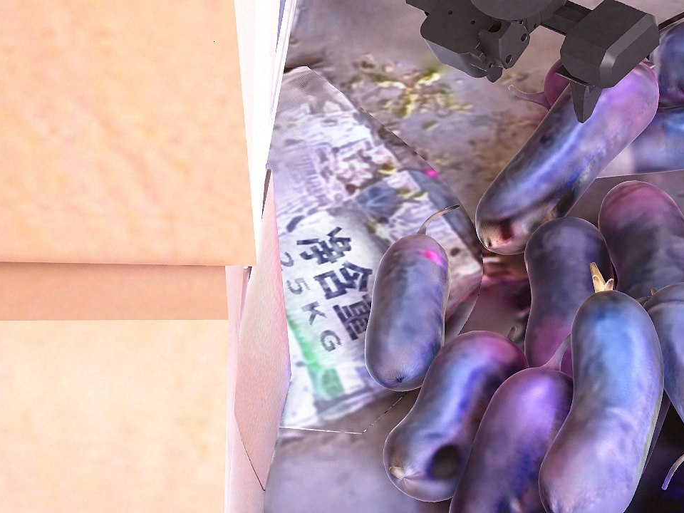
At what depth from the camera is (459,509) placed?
4.193ft

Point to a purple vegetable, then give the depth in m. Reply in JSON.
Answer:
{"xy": [626, 338], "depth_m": 1.274}

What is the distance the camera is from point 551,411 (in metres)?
1.283

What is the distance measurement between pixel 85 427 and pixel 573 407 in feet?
1.314

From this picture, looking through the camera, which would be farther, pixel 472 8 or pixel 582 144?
pixel 582 144

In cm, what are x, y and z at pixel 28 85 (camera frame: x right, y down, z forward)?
(-13.5, -7.4, 87.2)

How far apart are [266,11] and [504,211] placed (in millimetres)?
498

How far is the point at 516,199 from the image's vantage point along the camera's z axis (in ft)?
4.844

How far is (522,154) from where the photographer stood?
1.499 metres

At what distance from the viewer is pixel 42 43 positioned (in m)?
0.856

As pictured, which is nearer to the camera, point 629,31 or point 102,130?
point 102,130

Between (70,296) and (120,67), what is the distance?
4.80 inches

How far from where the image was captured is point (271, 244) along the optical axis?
130.9 centimetres

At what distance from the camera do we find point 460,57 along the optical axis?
1345 millimetres

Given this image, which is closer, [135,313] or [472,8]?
[135,313]

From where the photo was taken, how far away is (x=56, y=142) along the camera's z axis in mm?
894

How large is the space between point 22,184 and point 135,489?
17.1cm

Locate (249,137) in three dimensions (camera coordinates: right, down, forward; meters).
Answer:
(-0.041, -0.053, 0.905)
